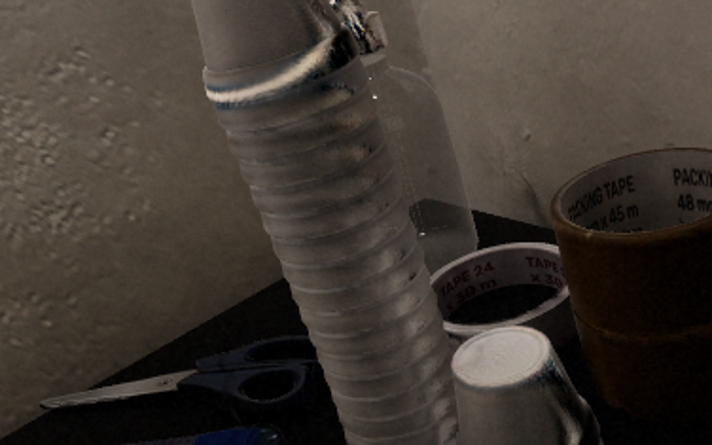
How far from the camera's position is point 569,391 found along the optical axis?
300 millimetres

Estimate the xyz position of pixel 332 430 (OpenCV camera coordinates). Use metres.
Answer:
(-0.012, 0.104, 0.421)

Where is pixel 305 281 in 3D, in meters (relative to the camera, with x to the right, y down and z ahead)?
(-0.018, 0.021, 0.304)

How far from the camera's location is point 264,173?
0.939ft

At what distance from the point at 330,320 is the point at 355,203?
0.048 meters

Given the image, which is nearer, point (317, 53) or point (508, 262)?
point (317, 53)

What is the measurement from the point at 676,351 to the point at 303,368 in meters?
0.203

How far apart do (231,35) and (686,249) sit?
0.593 feet

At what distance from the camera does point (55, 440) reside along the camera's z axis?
496 mm

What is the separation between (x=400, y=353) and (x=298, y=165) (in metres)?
0.083

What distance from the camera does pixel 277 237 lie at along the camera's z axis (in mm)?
301

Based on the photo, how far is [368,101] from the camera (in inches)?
11.39

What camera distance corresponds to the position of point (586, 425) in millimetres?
303

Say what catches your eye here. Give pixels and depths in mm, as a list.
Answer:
- blue handled scissors (296, 368): 457 mm
- brown tape roll (686, 207): 382 mm

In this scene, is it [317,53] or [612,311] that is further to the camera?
[612,311]

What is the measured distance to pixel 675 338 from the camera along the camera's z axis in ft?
1.075

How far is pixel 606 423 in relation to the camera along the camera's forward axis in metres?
0.362

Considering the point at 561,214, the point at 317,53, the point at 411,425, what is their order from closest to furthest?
the point at 317,53 → the point at 411,425 → the point at 561,214
